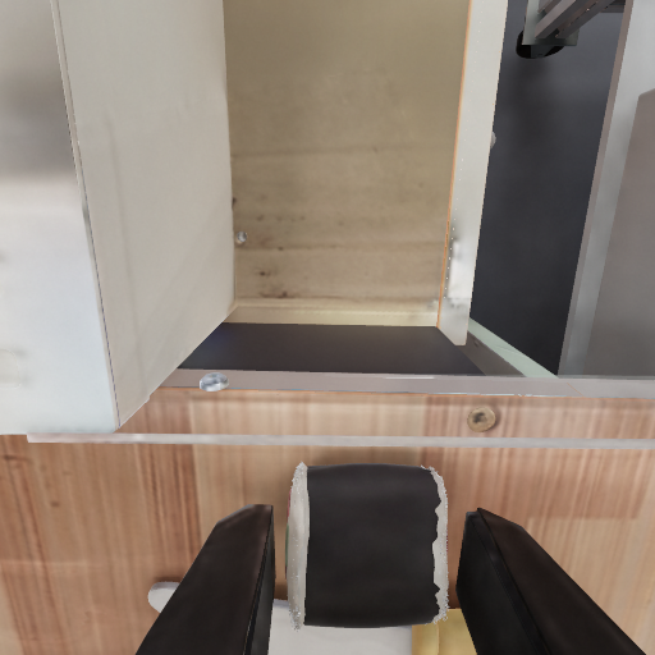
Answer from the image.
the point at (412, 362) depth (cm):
12.6
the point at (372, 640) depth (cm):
10.6
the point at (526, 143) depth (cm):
55.4
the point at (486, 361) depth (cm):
16.8
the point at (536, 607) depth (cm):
5.9
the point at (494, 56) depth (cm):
14.2
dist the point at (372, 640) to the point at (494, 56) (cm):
19.9
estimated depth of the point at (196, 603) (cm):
6.1
